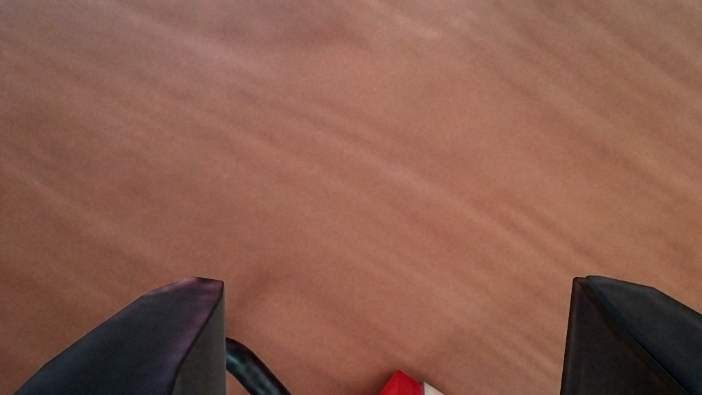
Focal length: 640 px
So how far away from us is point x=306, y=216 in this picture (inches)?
The camera is 8 in from point x=306, y=216.

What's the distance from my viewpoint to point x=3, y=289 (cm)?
21 cm, roughly.

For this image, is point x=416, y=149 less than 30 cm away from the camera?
Yes

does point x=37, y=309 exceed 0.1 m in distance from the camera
Yes

